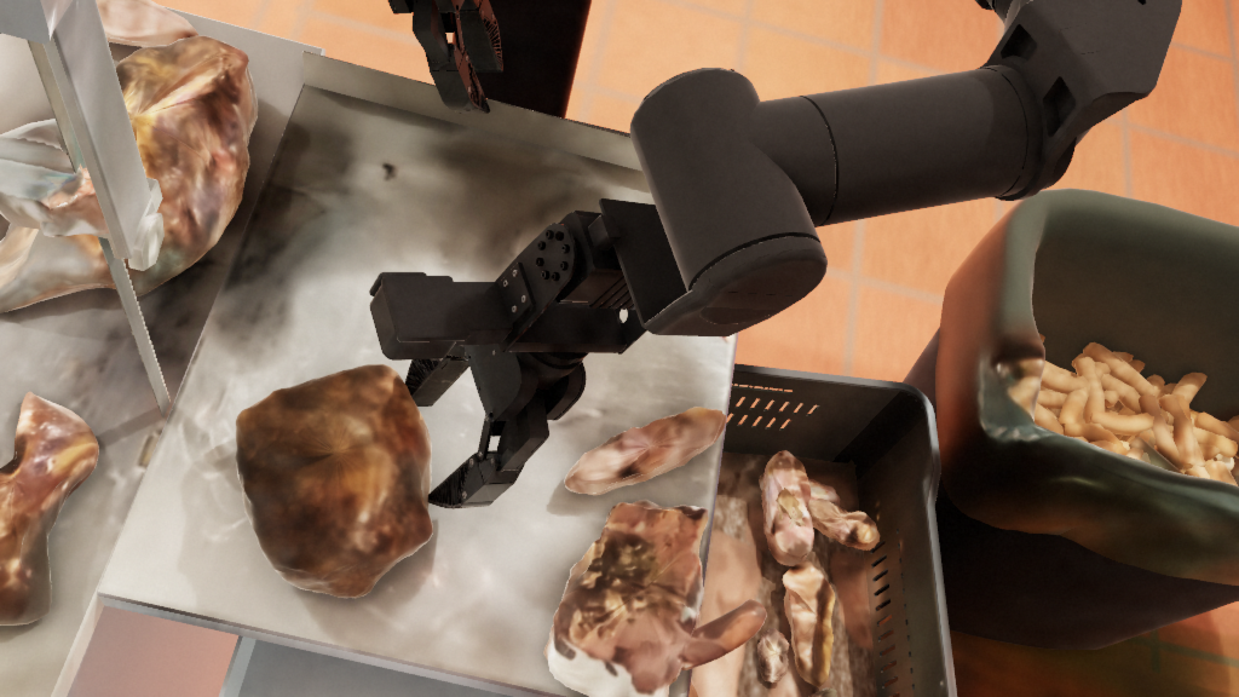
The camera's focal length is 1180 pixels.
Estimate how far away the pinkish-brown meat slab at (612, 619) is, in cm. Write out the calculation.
Real span ≈ 13.3 cm
Endpoints: (548, 664), (700, 560)
Span in pixels = √((700 − 548)² + (664 − 560)²) = 184 px
Depth = focal length × real span / span in pixels = 1180 × 13.3 / 184 = 85.3 cm
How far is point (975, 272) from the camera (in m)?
1.501
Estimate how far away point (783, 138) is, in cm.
62.0
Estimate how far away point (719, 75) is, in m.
0.630
